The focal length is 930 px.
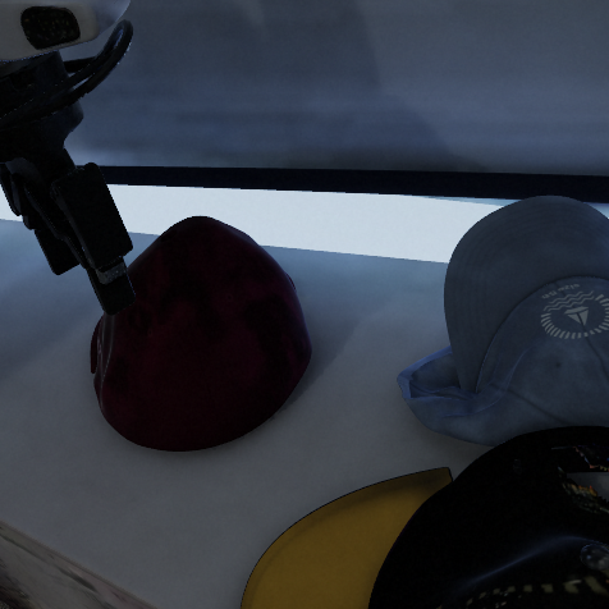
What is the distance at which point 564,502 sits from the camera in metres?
0.53

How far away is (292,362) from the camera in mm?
686

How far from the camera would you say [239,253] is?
674 millimetres

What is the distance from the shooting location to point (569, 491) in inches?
20.78

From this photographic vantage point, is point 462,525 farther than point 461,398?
No

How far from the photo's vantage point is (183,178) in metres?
0.95

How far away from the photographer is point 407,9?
716mm

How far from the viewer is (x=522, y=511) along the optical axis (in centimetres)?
53.5

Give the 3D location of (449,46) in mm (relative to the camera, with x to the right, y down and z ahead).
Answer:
(110, -197, 718)

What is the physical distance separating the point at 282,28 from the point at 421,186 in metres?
0.18

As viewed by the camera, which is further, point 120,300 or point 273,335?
point 273,335

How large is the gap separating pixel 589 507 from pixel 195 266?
0.30m

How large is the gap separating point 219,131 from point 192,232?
270 millimetres

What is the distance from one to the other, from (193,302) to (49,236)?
0.383 feet

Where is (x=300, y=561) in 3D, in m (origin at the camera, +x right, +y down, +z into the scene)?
(-0.003, 0.145, 0.528)

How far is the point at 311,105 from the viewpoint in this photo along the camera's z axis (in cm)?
82.7

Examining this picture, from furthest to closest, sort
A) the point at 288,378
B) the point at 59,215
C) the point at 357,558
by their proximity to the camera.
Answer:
the point at 288,378, the point at 59,215, the point at 357,558
